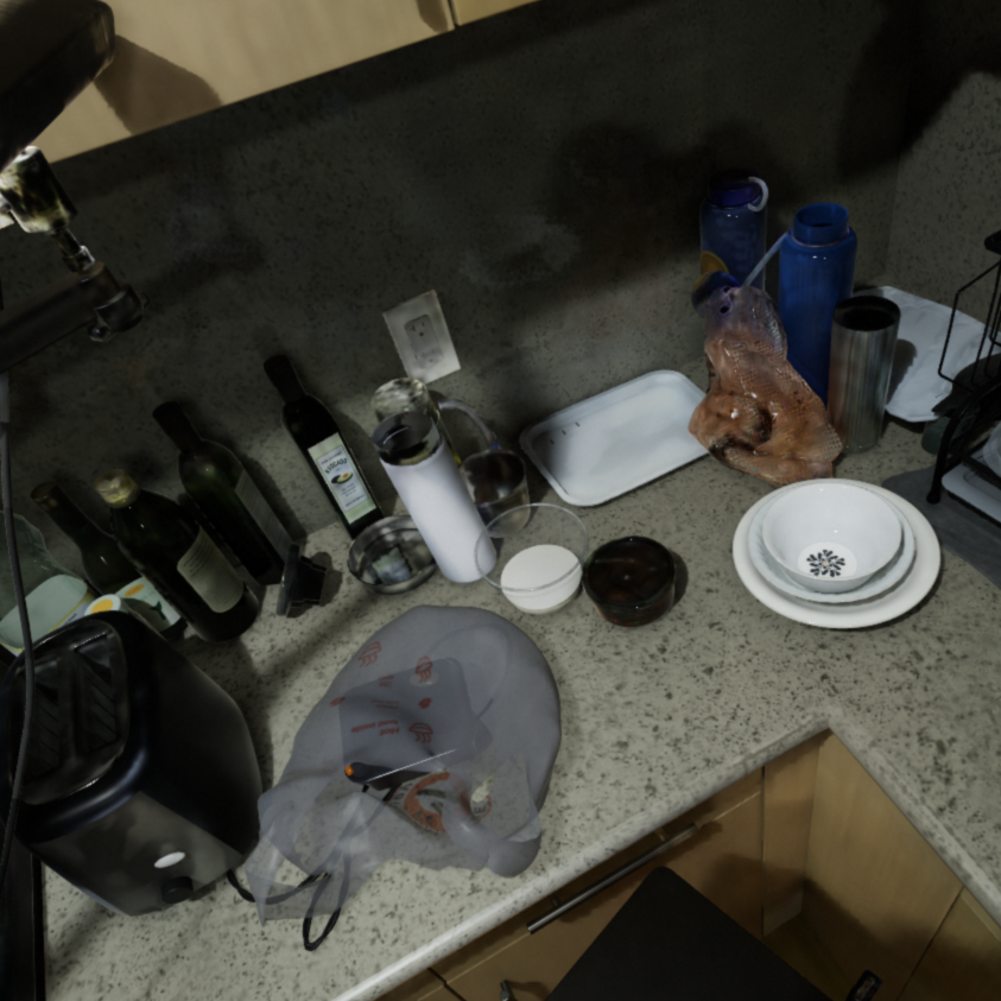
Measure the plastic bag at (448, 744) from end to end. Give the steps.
Actual size ≈ 27.1 cm
Endpoints: (280, 778), (560, 722)
Apparent size = √((560 − 280)² + (778 − 722)²) = 286 px
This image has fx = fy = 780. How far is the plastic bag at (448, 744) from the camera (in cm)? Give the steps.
Depth = focal length × actual size / apparent size = 780 × 27.1 / 286 = 73.9 cm
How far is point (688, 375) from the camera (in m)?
1.203
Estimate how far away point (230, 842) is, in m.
0.768
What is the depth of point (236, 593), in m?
0.967
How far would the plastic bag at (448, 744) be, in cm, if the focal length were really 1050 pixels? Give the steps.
Depth = focal length × actual size / apparent size = 1050 × 27.1 / 286 = 99.5 cm
